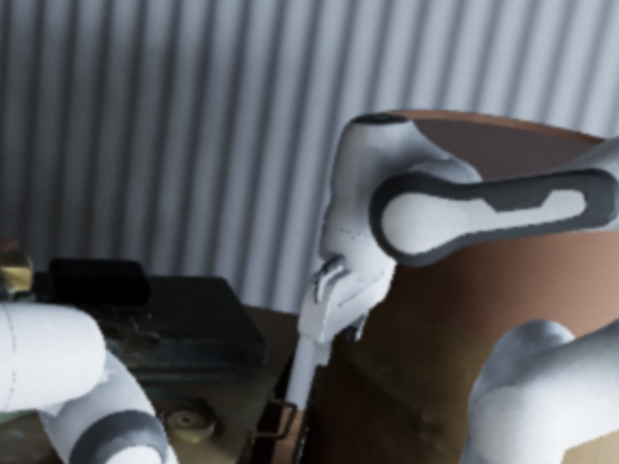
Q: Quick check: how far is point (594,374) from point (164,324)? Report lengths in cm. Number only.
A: 93
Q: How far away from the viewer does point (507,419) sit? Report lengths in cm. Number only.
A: 104
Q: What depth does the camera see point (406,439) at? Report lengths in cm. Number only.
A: 147
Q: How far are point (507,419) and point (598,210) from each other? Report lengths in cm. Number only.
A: 23
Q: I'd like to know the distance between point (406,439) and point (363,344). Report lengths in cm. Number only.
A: 15
